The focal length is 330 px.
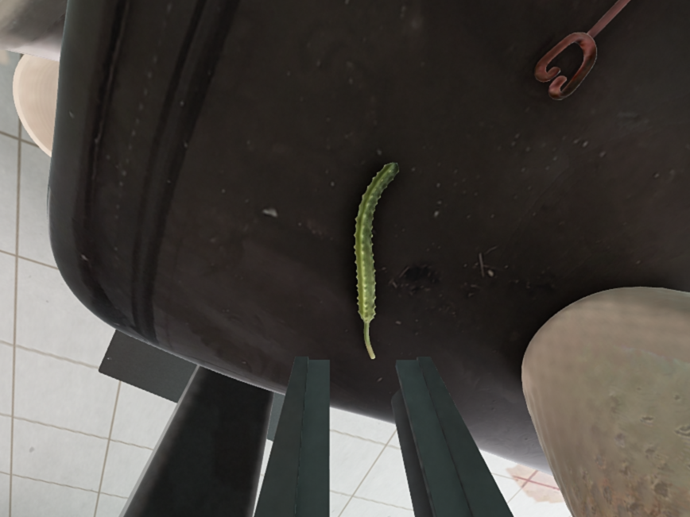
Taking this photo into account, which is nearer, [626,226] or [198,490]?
[626,226]

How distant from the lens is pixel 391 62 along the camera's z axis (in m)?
0.152

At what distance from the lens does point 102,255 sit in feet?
0.568

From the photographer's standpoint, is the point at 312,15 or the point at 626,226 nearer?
the point at 312,15

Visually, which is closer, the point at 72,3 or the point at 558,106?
the point at 72,3

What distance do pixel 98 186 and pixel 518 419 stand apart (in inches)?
12.37

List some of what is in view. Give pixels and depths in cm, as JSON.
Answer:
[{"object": "reddish-brown plant pot hanger", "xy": [586, 44], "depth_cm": 14.6}]

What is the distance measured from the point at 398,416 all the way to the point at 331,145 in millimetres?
122

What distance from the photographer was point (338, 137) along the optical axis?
0.524 ft

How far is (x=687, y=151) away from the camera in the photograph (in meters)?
0.180

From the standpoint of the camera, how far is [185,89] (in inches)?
5.39

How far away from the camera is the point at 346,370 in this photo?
0.721ft

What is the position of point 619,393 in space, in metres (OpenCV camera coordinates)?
(0.117, 0.058, 0.144)

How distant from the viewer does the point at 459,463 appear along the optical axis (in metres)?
0.081

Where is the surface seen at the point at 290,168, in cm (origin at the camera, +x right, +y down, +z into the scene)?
(-2.8, -4.4, 16.2)

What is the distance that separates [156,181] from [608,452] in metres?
0.229

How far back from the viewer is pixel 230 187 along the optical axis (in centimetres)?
16.0

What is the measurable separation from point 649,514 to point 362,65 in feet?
0.673
